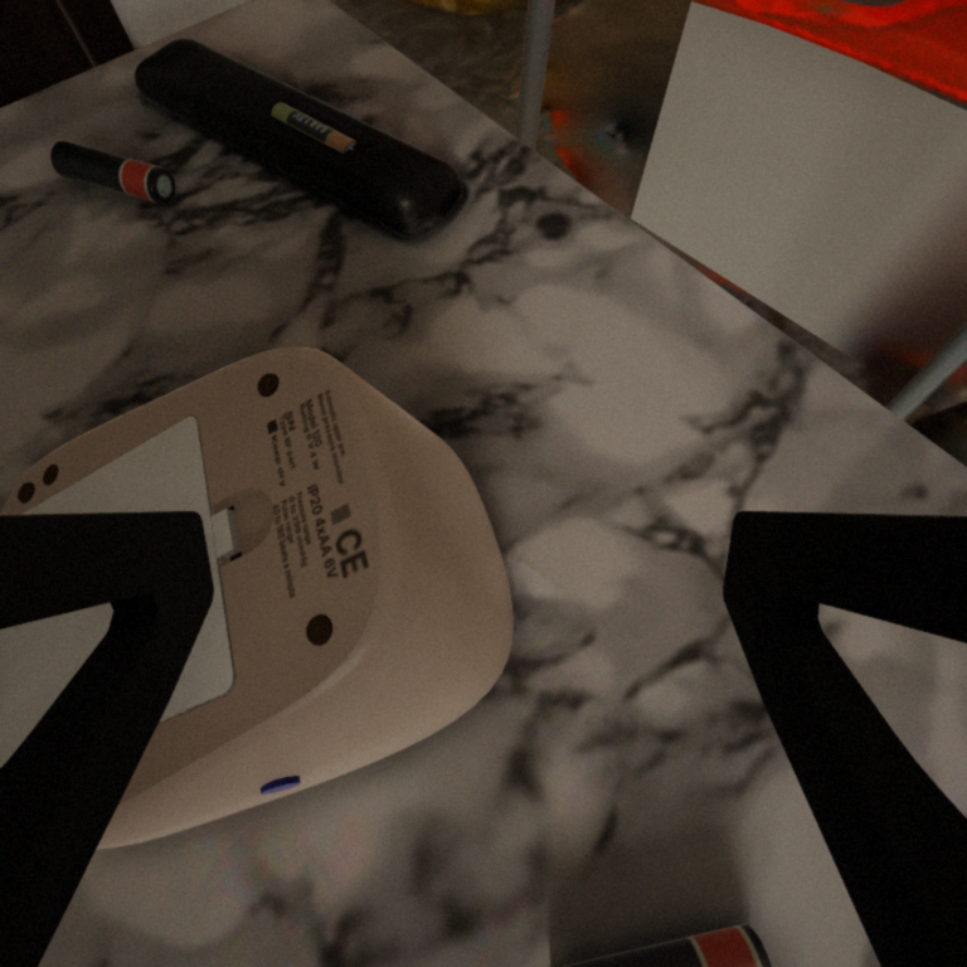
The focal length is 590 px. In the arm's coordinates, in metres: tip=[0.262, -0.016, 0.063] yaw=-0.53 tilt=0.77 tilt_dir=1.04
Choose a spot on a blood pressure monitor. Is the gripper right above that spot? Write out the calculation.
Blood pressure monitor: at (377, 665)
Where the gripper would land: (473, 631)
Gap right in the picture ≈ -0.018 m
Gap up in the picture ≈ -0.012 m
Picture right, in the arm's axes = (cos(yaw), sin(yaw)) = (cos(-0.53), sin(-0.53)) = (0.863, -0.506)
Picture up, in the arm's axes = (-sin(yaw), cos(yaw)) = (0.506, 0.863)
Move = gap right × picture right + gap up × picture up = -0.018 × (0.863, -0.506) + (-0.012) × (0.506, 0.863) = (-0.022, -0.001) m
Goal = tip + move = (0.262, -0.016) + (-0.022, -0.001) = (0.240, -0.017) m
Distance to move = √((-0.022)² + (-0.001)²) = 0.022 m
Lined up (within 0.02 m)? 0.022 ≥ 0.02, so no
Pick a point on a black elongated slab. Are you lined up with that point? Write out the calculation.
Black elongated slab: at (278, 127)
Where the gripper would land: (473, 631)
Gap right in the picture ≈ -0.085 m
Gap up in the picture ≈ 0.214 m
Picture right, in the arm's axes = (cos(yaw), sin(yaw)) = (cos(-0.53), sin(-0.53)) = (0.863, -0.506)
Picture up, in the arm's axes = (-sin(yaw), cos(yaw)) = (0.506, 0.863)
Move = gap right × picture right + gap up × picture up = -0.085 × (0.863, -0.506) + 0.214 × (0.506, 0.863) = (0.035, 0.228) m
Goal = tip + move = (0.262, -0.016) + (0.035, 0.228) = (0.297, 0.212) m
Distance to move = √(0.035² + 0.228²) = 0.231 m
Lined up (within 0.02 m)? 0.231 ≥ 0.02, so no
